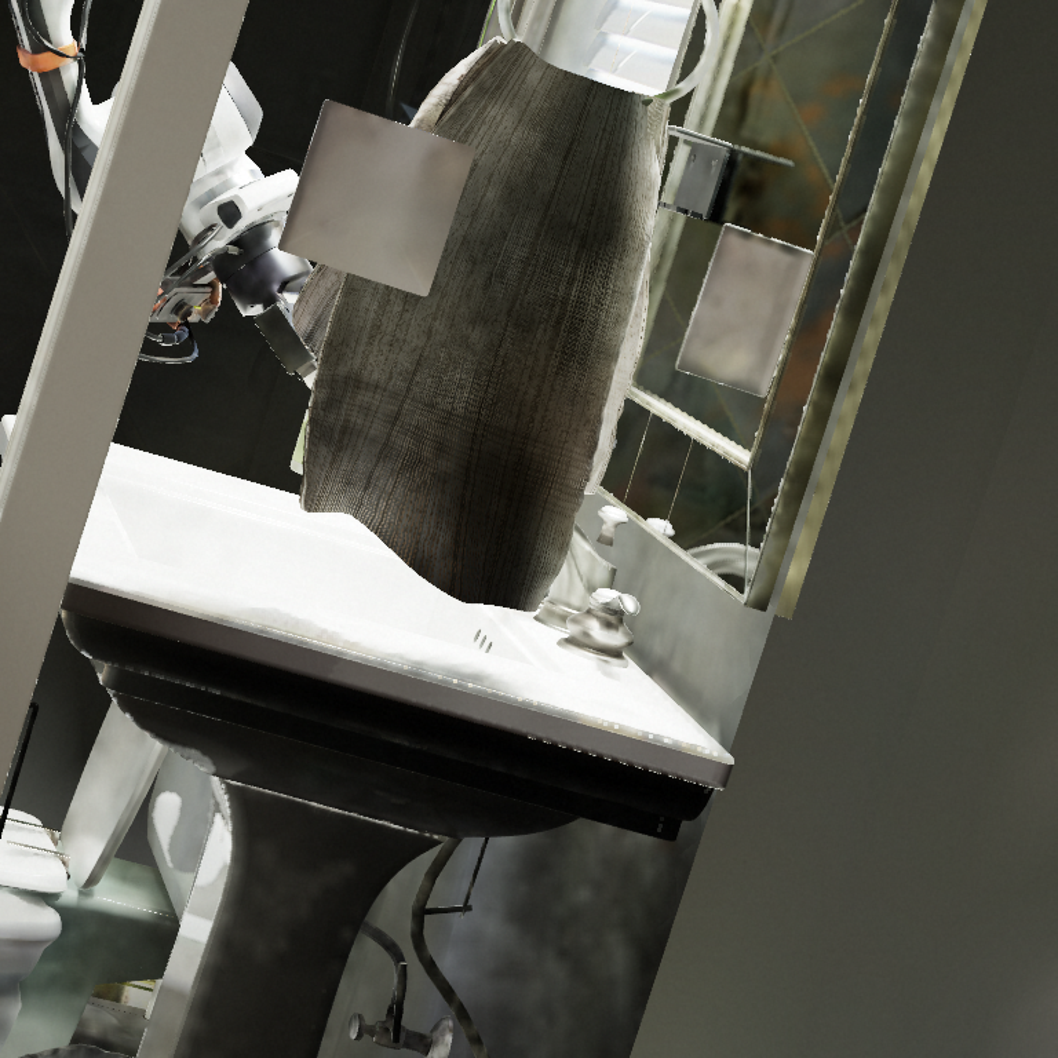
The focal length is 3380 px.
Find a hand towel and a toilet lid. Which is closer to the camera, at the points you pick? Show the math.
Hand towel: at (537, 276), depth ≈ 255.7 cm
Toilet lid: at (105, 792), depth ≈ 369.2 cm
Depths: 255.7 < 369.2
Closer: hand towel
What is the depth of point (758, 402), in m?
2.775
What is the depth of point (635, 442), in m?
3.061
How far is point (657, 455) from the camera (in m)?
2.981
